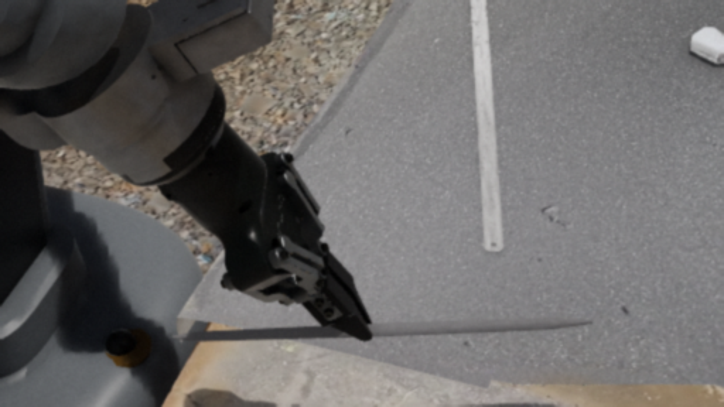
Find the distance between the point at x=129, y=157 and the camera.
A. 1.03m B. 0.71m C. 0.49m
B.
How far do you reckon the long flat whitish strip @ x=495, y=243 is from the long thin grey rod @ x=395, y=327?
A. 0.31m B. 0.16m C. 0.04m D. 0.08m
B.
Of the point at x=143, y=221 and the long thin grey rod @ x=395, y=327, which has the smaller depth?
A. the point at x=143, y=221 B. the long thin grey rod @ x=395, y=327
B.
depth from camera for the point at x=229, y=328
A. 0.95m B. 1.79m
A.
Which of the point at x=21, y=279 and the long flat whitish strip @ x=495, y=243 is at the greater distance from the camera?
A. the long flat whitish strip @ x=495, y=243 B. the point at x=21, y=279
B.
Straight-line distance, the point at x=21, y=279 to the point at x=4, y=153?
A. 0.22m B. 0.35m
A.
